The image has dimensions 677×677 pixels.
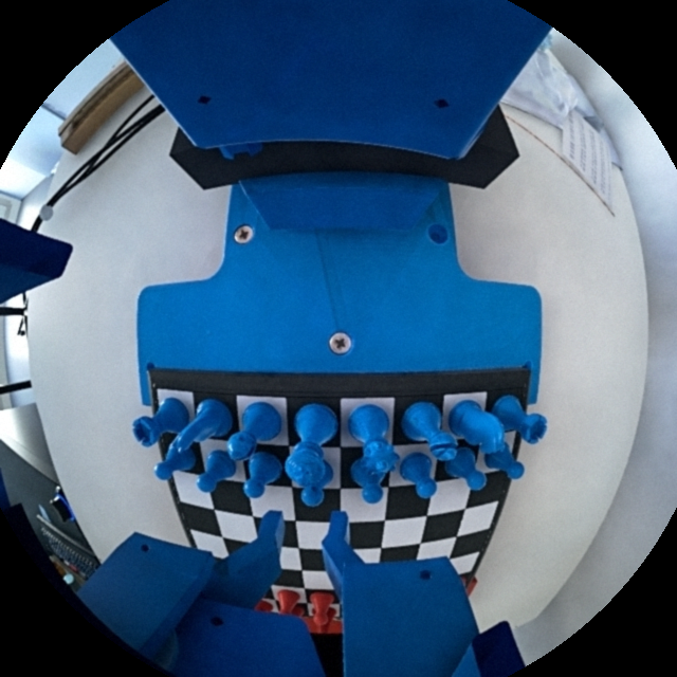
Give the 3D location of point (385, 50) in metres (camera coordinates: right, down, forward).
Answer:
(0.004, -0.024, 0.012)

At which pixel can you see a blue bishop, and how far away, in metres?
(419,424), 0.091 metres

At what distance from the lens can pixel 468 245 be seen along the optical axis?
11.5 centimetres

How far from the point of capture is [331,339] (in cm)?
10.7

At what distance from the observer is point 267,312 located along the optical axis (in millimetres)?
106

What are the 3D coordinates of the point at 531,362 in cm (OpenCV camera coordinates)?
(9.9, 1.2, 10.7)

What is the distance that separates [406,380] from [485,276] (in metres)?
0.07

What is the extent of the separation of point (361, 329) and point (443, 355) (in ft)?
0.12

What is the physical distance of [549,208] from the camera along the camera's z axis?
113 mm

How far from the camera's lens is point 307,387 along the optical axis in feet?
0.33

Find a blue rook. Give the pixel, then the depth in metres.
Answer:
(144, 430), 0.081 metres

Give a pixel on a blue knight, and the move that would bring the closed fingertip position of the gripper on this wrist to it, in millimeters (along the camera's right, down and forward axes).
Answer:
(493, 433), offset (55, -26, 5)

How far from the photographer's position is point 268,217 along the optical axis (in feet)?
0.30

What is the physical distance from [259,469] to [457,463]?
0.08 m

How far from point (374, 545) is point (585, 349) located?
0.18 meters

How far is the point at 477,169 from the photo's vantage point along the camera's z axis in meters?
0.06

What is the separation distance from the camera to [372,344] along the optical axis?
0.11 metres

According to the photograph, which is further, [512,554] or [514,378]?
[512,554]
